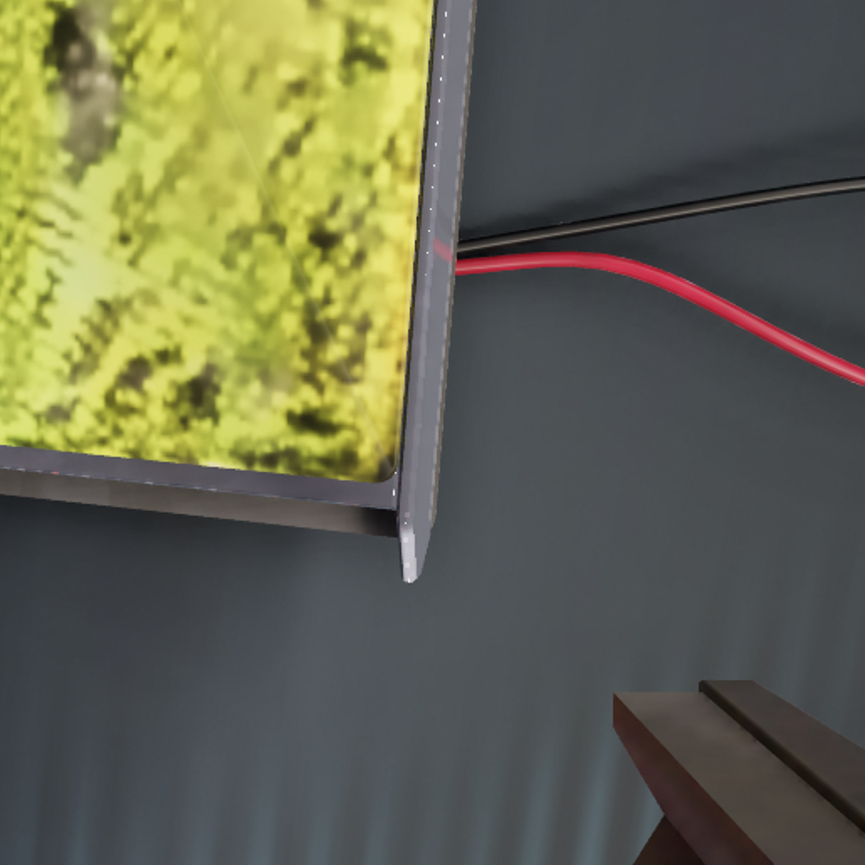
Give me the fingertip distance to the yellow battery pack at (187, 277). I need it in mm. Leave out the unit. 58
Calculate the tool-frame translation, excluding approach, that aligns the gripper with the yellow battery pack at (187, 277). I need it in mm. left 1, then up 45
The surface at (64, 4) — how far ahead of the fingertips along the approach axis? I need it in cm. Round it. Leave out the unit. 4
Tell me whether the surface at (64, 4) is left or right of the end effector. left
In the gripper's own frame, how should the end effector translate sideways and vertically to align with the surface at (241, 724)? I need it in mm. right 6, then down 17
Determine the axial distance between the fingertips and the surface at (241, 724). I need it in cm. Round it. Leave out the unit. 7
